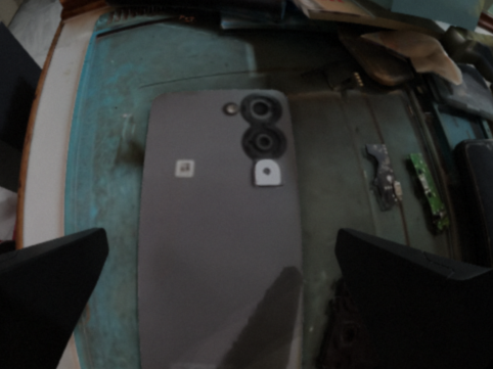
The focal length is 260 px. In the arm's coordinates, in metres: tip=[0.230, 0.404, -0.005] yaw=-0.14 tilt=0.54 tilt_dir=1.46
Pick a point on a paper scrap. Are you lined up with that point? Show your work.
Paper scrap: at (414, 43)
Going straight down, the gripper lands at: (222, 247)
Gap right in the picture ≈ 0.124 m
Gap up in the picture ≈ 0.121 m
Picture right, in the arm's axes = (cos(yaw), sin(yaw)) = (cos(-0.14), sin(-0.14)) = (0.990, -0.140)
Picture up, in the arm's axes = (-sin(yaw), cos(yaw)) = (0.140, 0.990)
Move = gap right * picture right + gap up * picture up = 0.124 * (0.990, -0.140) + 0.121 * (0.140, 0.990) = (0.140, 0.102) m
New position = tip + move = (0.230, 0.404) + (0.140, 0.102) = (0.370, 0.506) m
Length of the move = sqrt(0.140^2 + 0.102^2) = 0.173 m
Lined up (within 0.02 m)? 0.173 >= 0.02, so no
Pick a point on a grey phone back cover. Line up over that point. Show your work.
Grey phone back cover: at (192, 229)
Going straight down, the gripper lands at: (222, 247)
Gap right in the picture ≈ -0.013 m
Gap up in the picture ≈ 0.008 m
Picture right, in the arm's axes = (cos(yaw), sin(yaw)) = (cos(-0.14), sin(-0.14)) = (0.990, -0.140)
Picture up, in the arm's axes = (-sin(yaw), cos(yaw)) = (0.140, 0.990)
Move = gap right * picture right + gap up * picture up = -0.013 * (0.990, -0.140) + 0.008 * (0.140, 0.990) = (-0.012, 0.010) m
New position = tip + move = (0.230, 0.404) + (-0.012, 0.010) = (0.218, 0.414) m
Length of the move = sqrt((-0.012)^2 + 0.010^2) = 0.016 m
Lined up already (within 0.02 m)? 0.016 < 0.02, so yes
